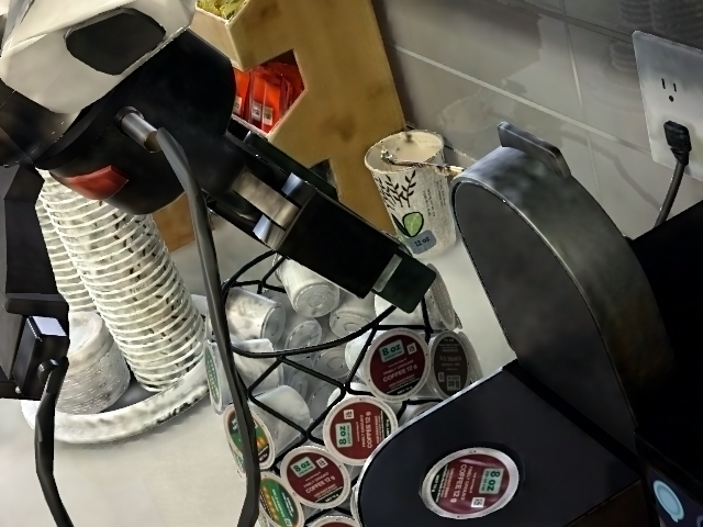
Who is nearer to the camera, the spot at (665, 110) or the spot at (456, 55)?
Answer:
the spot at (665, 110)
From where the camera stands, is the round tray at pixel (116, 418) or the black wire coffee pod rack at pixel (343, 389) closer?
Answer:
the black wire coffee pod rack
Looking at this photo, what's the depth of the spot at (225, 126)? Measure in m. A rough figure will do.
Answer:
0.47 m
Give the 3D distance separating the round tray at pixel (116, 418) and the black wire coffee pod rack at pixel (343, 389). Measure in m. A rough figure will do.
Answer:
0.49 m
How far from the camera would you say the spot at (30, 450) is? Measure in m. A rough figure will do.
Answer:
1.29 m
